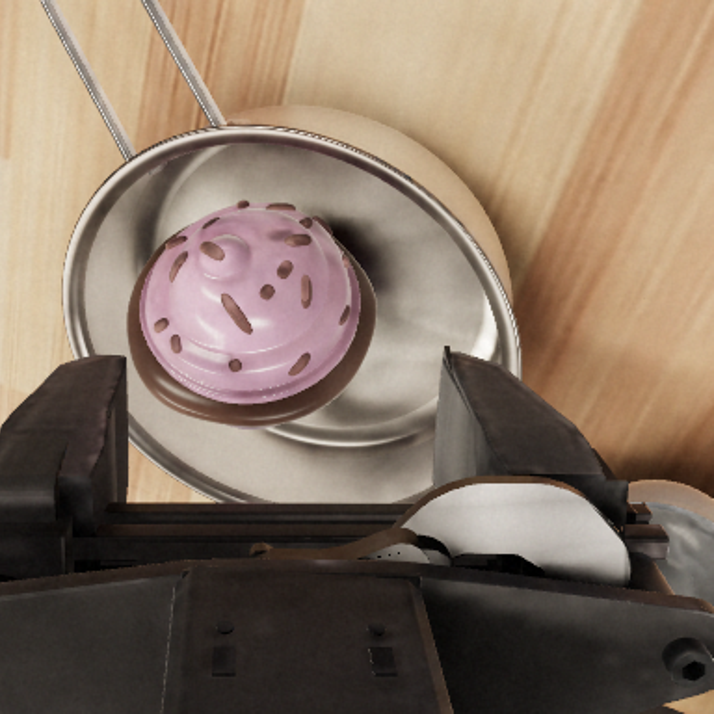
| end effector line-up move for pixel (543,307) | Right by 59 millimeters, up by 5 millimeters |
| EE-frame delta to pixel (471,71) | Right by 38 millimeters, up by 55 millimeters, forward by 42 millimeters |
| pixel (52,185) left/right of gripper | Left |
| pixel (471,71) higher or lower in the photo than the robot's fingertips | Higher |
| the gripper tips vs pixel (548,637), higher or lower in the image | Higher |
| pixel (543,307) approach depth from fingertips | 46 millimeters |
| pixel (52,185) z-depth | 249 millimeters |
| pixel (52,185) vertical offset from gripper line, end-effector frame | Up by 24 millimeters |
